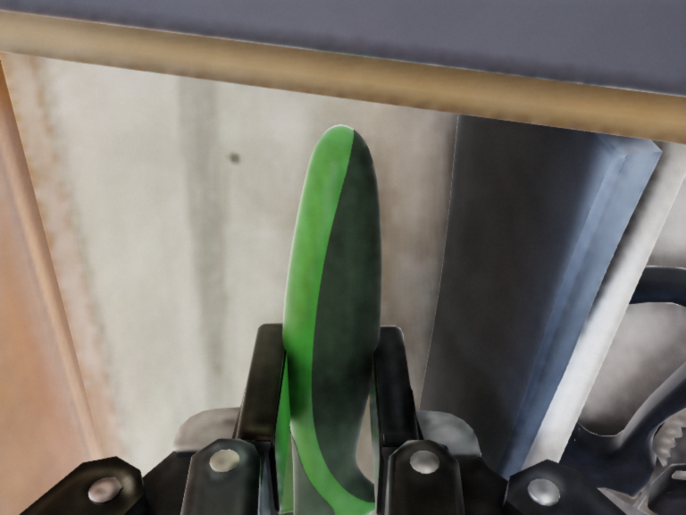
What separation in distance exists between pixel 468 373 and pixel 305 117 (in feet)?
0.222

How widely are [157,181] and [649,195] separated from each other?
9.5 centimetres

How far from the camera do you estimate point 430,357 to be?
16.7 cm

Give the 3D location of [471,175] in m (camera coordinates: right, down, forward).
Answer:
(0.026, -0.016, 0.128)

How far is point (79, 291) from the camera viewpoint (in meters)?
0.120

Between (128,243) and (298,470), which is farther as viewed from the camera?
(298,470)

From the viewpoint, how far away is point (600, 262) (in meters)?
0.094

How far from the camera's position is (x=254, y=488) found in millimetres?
101

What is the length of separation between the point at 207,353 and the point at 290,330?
0.211 feet

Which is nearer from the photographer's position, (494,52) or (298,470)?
(494,52)

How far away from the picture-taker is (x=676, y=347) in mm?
158

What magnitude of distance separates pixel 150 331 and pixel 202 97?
55mm

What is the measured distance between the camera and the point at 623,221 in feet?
0.290

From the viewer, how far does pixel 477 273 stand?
0.434 feet

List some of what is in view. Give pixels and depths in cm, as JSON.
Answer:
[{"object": "green handled knife", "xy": [341, 374], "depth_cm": 13.4}]

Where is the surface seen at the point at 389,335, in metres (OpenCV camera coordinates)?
(0.010, 0.017, 0.141)

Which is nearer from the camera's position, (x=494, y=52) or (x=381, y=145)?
(x=494, y=52)

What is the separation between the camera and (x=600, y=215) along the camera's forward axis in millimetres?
87
